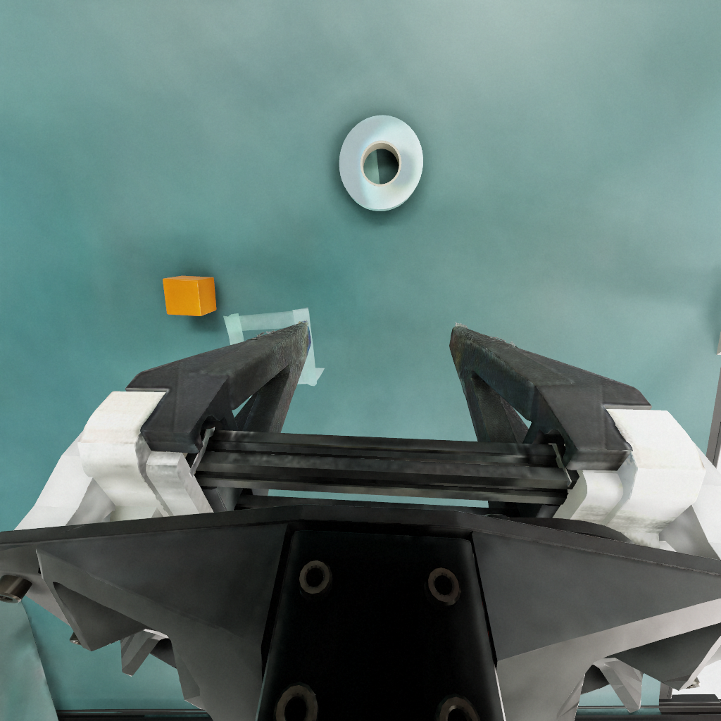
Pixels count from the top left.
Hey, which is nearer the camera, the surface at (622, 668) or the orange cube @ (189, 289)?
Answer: It looks like the surface at (622, 668) is nearer.
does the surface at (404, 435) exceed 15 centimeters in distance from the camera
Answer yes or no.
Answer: yes
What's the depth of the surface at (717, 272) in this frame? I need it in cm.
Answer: It's roughly 24.2 centimeters from the lens.
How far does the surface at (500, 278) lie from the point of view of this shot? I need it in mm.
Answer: 252 millimeters.
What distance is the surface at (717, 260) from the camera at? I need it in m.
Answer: Roughly 0.240 meters.
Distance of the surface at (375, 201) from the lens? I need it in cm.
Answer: 22.7 centimeters.
